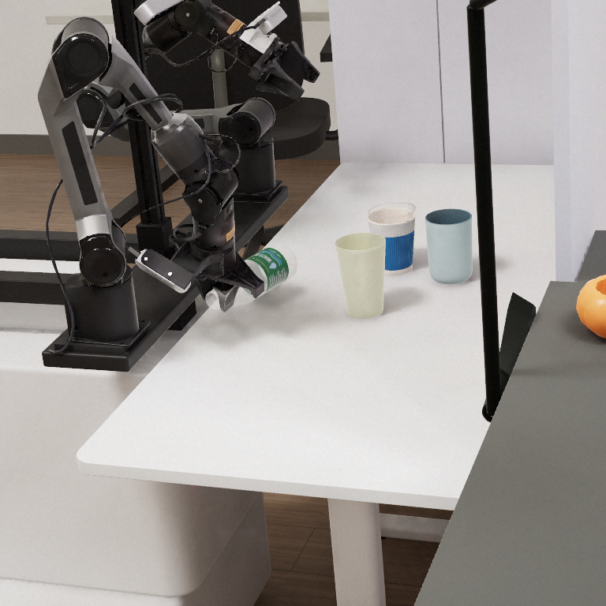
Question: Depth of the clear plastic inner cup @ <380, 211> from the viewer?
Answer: 2.28 m

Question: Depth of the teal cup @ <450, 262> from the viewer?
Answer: 2.18 m

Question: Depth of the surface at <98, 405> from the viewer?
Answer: 2.21 m

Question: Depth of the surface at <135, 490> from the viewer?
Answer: 2.26 m

